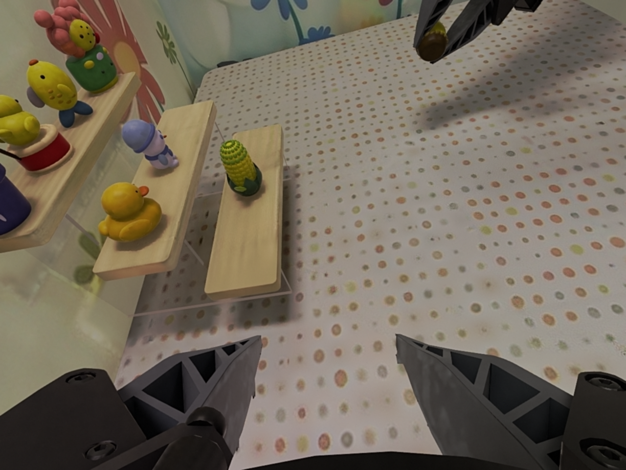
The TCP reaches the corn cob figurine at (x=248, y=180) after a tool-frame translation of 5.9 centimetres left, 7.7 centimetres up and 16.2 centimetres forward.
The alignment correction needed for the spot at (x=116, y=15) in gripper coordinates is 22.5 centimetres left and 26.9 centimetres up.
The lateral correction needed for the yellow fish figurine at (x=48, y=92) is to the left.
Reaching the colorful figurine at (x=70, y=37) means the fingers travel 19.6 centimetres left, 18.8 centimetres up and 15.8 centimetres forward.
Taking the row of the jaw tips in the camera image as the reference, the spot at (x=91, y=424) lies below it.
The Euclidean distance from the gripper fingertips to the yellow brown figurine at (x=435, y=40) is 31.4 centimetres.
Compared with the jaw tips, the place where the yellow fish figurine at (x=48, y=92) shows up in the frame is higher.
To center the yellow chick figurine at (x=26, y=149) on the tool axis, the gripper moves 18.8 centimetres left and 9.2 centimetres up.
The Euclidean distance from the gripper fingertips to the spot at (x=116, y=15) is 44.7 centimetres.
